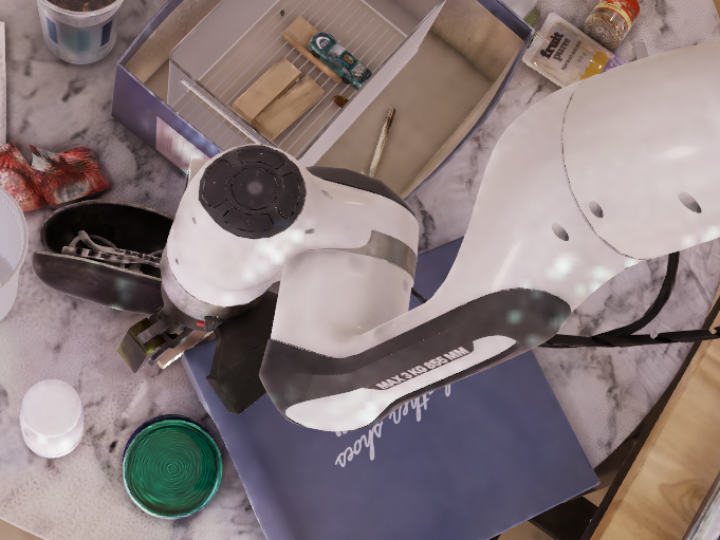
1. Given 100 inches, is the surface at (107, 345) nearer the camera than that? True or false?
true
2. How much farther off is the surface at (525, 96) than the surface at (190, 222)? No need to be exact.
19 inches
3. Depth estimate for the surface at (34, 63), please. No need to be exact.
46 inches
